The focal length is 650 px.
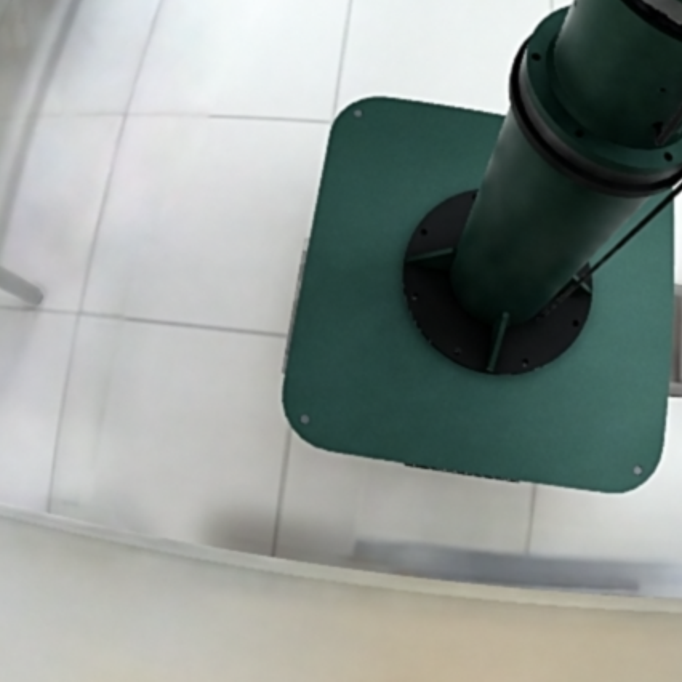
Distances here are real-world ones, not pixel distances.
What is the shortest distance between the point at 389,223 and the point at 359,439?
28.3cm

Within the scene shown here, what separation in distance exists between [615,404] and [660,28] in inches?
23.33

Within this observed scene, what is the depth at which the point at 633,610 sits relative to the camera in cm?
13.6

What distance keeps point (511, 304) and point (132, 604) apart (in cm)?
61.5

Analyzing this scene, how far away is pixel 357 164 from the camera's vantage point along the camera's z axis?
0.858 meters

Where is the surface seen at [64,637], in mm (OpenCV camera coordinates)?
(-68, 72, 137)

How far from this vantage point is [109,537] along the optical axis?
0.492 ft

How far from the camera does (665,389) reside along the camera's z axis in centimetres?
77.8

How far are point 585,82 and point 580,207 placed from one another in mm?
114

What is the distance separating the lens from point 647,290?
0.807m

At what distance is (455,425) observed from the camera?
30.71 inches

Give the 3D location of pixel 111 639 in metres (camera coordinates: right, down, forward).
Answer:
(-0.055, 0.071, 0.137)

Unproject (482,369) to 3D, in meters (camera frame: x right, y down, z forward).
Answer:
(0.174, 0.033, 0.783)

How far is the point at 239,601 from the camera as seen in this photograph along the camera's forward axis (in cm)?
13.8

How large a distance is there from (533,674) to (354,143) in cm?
81.3

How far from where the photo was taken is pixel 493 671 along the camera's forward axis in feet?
0.434

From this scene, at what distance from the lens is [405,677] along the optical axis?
13.3cm
